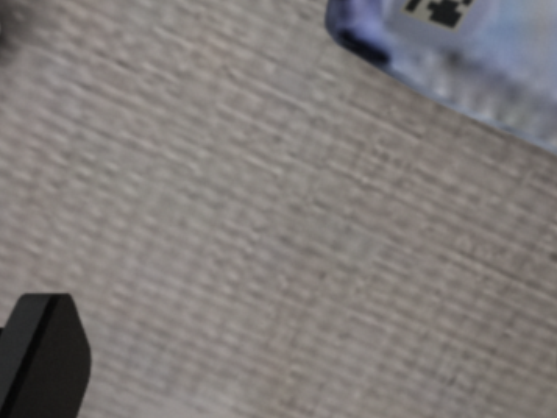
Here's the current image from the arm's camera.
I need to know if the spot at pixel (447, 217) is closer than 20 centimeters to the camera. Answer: No.
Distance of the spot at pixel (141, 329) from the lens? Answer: 33.3 centimeters.
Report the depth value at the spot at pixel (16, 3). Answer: 28.1 centimeters.
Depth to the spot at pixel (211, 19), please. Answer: 27.7 centimeters.
